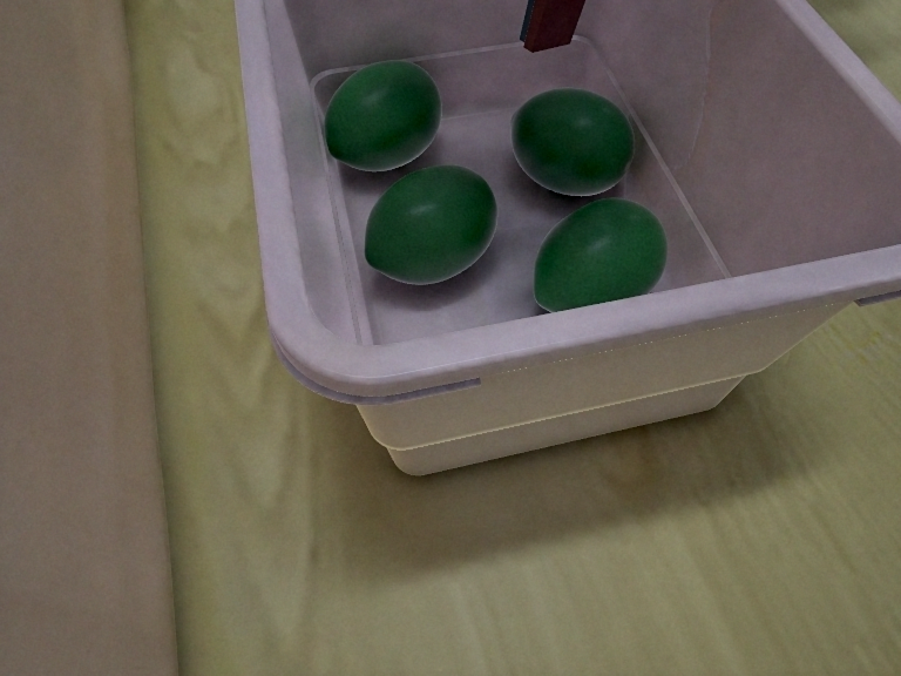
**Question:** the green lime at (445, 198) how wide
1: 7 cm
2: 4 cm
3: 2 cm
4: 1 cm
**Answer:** 1

